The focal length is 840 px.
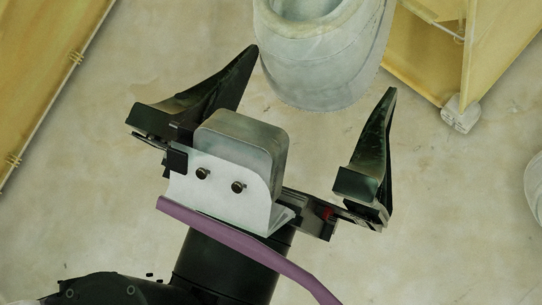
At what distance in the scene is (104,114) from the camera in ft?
2.56

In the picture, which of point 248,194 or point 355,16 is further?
point 355,16

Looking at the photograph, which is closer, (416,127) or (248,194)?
(248,194)

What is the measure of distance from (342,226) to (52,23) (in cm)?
30.8

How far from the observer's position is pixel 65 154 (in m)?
0.77

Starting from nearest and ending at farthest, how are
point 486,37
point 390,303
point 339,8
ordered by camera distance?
point 339,8 < point 486,37 < point 390,303

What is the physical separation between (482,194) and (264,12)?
0.994 ft

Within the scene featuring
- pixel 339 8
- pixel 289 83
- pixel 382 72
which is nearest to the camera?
pixel 339 8

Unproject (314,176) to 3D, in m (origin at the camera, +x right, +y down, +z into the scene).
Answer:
(0.038, 0.021, 0.725)

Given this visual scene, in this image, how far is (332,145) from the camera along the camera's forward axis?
0.73 m

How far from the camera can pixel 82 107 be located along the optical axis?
2.575 feet

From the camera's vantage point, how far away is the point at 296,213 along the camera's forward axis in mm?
427

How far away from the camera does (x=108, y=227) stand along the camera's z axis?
745 millimetres

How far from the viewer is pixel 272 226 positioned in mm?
393

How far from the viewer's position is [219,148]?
0.38m

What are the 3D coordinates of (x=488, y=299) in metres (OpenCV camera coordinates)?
(0.172, 0.117, 0.669)

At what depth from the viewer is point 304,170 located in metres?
0.73

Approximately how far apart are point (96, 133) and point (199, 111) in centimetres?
30.9

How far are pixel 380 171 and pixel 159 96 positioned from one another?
0.37 m

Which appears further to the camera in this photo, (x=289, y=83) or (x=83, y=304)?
(x=289, y=83)

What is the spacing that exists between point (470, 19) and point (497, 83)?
0.709 ft

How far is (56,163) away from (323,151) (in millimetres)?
246

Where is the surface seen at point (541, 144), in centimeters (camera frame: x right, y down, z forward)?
(22.4, -0.7, 69.9)
